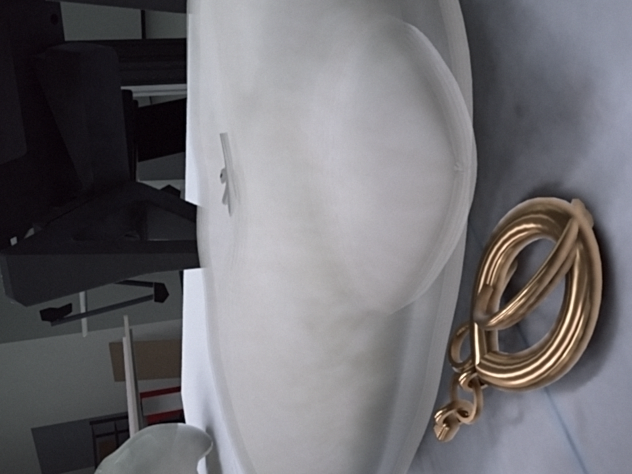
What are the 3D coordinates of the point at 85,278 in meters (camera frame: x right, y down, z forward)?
(-0.071, 0.013, 0.232)

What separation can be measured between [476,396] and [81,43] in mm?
208

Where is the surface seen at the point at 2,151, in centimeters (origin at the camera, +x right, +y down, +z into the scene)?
(-9.5, -2.6, 22.7)

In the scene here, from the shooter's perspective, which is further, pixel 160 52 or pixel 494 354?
pixel 160 52

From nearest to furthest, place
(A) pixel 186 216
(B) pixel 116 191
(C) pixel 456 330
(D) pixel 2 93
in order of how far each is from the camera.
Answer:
(C) pixel 456 330 → (D) pixel 2 93 → (A) pixel 186 216 → (B) pixel 116 191

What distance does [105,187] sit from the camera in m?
0.275

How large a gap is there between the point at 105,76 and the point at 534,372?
21.1 centimetres

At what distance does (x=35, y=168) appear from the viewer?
10.66 inches

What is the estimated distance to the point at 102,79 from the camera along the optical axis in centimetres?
26.2

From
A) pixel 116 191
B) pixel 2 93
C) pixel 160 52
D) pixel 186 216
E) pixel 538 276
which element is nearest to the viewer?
pixel 538 276

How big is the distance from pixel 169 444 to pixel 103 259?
31.5cm

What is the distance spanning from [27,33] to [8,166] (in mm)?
46

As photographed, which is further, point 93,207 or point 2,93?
point 93,207

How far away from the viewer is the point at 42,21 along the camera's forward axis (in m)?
0.260

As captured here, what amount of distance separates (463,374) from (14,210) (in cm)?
20.6

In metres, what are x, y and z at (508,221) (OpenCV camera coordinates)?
(0.026, -0.002, 0.098)

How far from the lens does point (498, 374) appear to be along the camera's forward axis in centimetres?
10.0

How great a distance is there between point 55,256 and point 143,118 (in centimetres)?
63.2

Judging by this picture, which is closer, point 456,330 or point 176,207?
point 456,330

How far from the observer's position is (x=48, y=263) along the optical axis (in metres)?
0.230

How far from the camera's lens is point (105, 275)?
0.231m

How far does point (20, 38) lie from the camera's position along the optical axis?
0.253 meters

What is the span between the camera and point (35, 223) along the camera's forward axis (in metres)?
0.251
